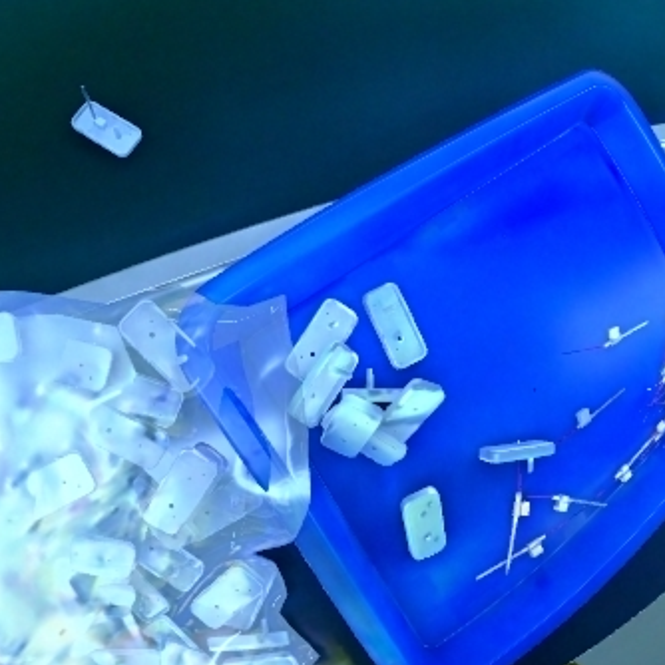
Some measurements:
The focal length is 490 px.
From where the picture was taken, the blue tray at pixel (604,194) is about 0.294 m away.
The range from the camera to point (516,176) is 0.279 m.
The range from the camera to point (604,158) is 0.298 m.
Comparing point (253,576) and point (528,249), the more distant object is point (528,249).
Along the camera's viewing axis, point (399,570) is 0.243 m out.
Point (650,514) has a depth from the camera of 0.251 m.
